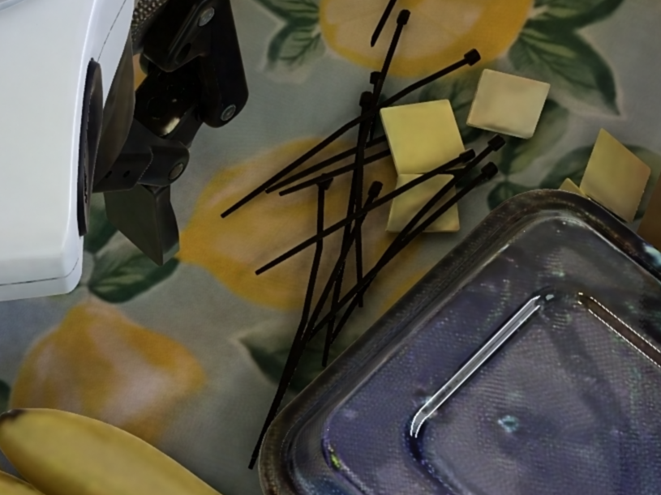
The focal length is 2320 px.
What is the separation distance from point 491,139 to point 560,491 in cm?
15.2

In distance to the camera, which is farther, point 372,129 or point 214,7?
point 372,129

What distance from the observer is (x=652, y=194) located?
2.537 feet

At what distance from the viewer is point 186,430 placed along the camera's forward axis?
0.757 metres

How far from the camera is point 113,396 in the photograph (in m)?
0.760

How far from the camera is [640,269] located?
0.731 metres

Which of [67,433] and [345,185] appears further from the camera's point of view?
[345,185]

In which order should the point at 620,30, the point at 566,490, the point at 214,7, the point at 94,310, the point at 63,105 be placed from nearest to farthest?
the point at 63,105 → the point at 214,7 → the point at 566,490 → the point at 94,310 → the point at 620,30

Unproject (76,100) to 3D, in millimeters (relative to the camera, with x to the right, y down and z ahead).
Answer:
(-46, -27, 424)

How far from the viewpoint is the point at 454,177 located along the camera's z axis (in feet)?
2.613

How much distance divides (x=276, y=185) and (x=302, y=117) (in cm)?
3.5

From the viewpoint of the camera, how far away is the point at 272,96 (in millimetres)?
821

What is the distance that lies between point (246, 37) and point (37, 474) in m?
0.200

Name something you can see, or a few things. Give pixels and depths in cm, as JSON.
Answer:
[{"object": "black zip tie", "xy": [294, 344], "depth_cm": 77.2}]

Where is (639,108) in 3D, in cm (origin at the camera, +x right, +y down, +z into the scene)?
(11.0, -5.0, 82.5)

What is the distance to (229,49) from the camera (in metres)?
0.578

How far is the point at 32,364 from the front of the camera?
30.51 inches

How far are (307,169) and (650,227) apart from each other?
0.119 meters
